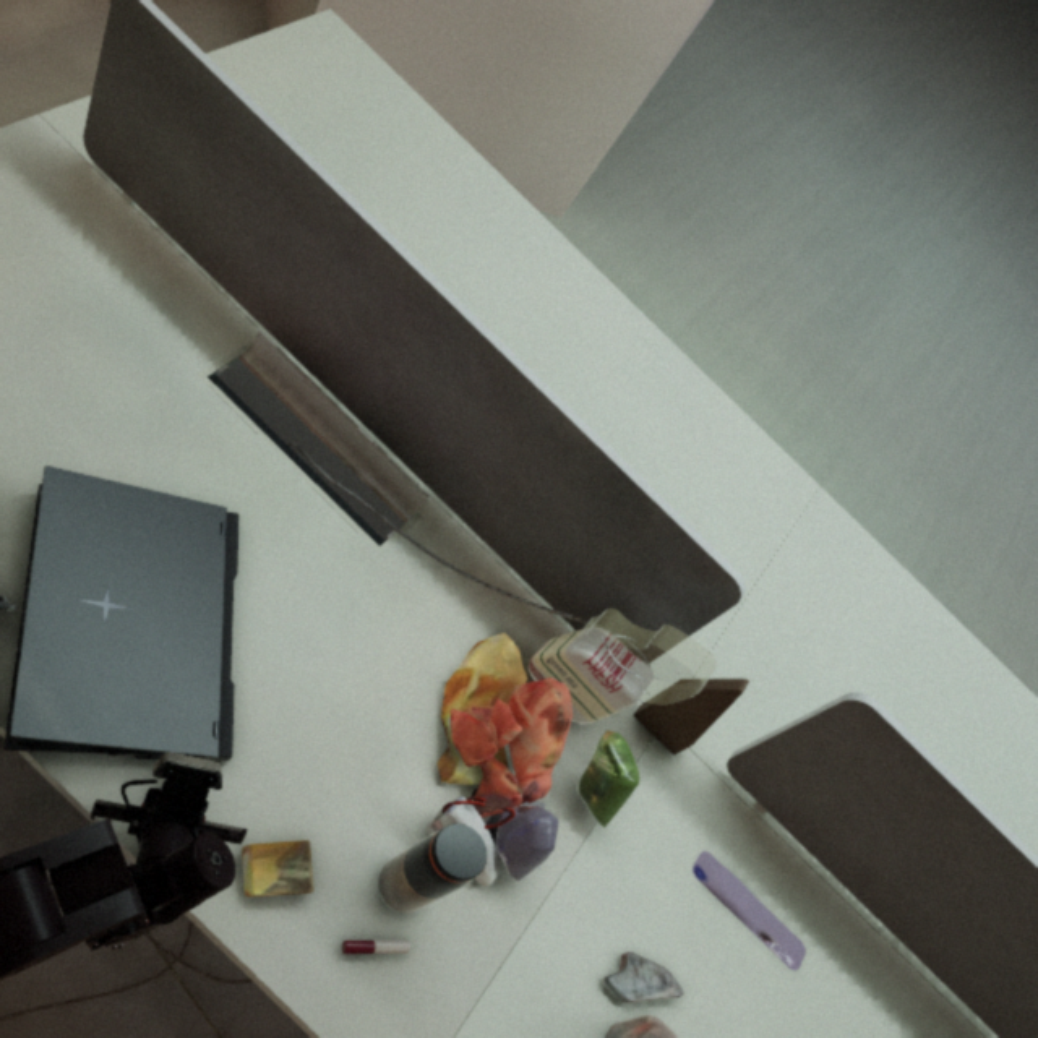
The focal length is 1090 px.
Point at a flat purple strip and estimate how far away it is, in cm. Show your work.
Position in the image: (706, 863)
Edges: (697, 859), (802, 961)
Apparent size = sqrt((802 - 697)^2 + (961 - 859)^2) = 146 px
True size ≈ 22.0 cm
Depth = focal length * true size / apparent size = 1090 * 22.0 / 146 = 164.2 cm
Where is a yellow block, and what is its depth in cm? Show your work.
Position in the image: (286, 865)
Edges: (243, 871), (312, 866)
Apparent size = sqrt((312 - 243)^2 + (871 - 866)^2) = 69 px
True size ≈ 8.3 cm
Depth = focal length * true size / apparent size = 1090 * 8.3 / 69 = 131.1 cm
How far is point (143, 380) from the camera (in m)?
1.587
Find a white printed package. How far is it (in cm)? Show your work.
Position in the image: (604, 667)
Edges: (608, 608), (632, 705)
Apparent size = sqrt((632 - 608)^2 + (705 - 608)^2) = 100 px
True size ≈ 14.1 cm
Depth = focal length * true size / apparent size = 1090 * 14.1 / 100 = 153.7 cm
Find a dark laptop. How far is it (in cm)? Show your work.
Position in the image: (96, 587)
Edges: (117, 755), (151, 489)
Apparent size = sqrt((151 - 117)^2 + (755 - 489)^2) = 268 px
True size ≈ 35.6 cm
Depth = focal length * true size / apparent size = 1090 * 35.6 / 268 = 144.8 cm
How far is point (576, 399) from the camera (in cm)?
199.4
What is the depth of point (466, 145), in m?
2.201
